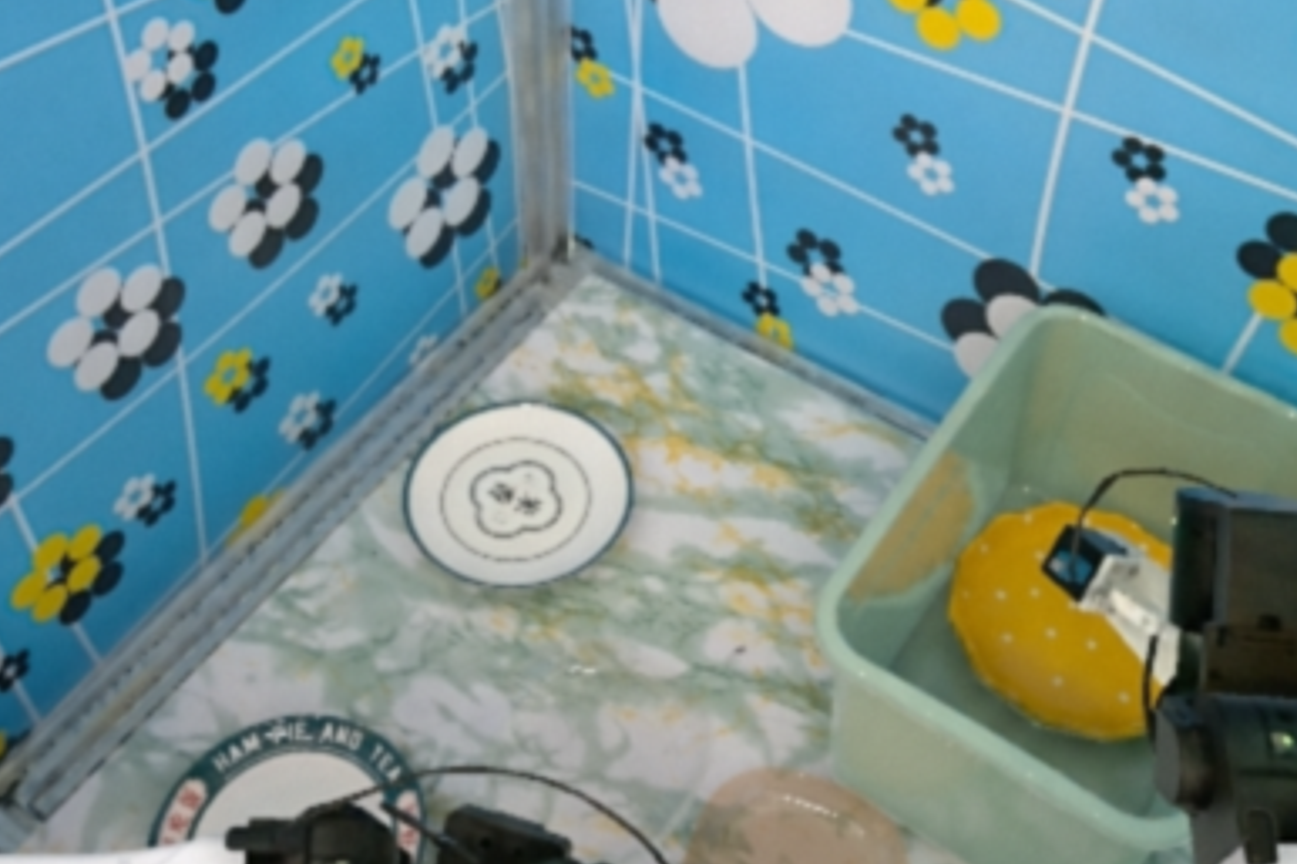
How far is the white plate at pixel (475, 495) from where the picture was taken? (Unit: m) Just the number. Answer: 1.24
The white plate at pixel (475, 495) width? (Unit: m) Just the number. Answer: 0.18
